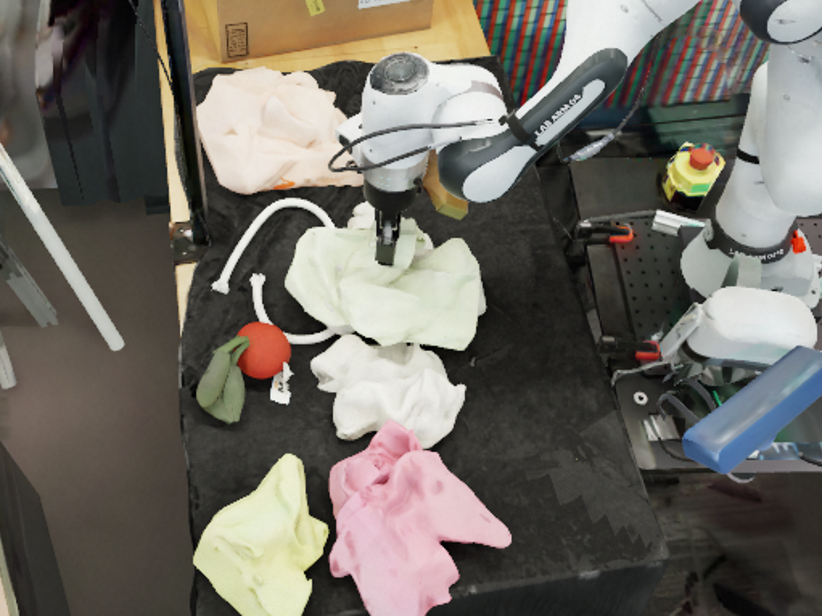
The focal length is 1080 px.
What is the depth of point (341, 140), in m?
1.422
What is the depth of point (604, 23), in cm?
120.5
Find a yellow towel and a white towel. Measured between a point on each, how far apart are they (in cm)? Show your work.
Yellow towel: pixel (269, 554), depth ≈ 132.6 cm
White towel: pixel (401, 367), depth ≈ 150.3 cm
Gap across the image ≈ 26.0 cm
Depth gap = 150.3 - 132.6 = 17.7 cm
Straight-line distance = sqrt(gap across the image^2 + depth gap^2) = sqrt(26.0^2 + 17.7^2) = 31.5 cm
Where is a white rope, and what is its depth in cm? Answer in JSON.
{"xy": [221, 282], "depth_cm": 159.3}
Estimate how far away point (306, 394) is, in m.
1.514
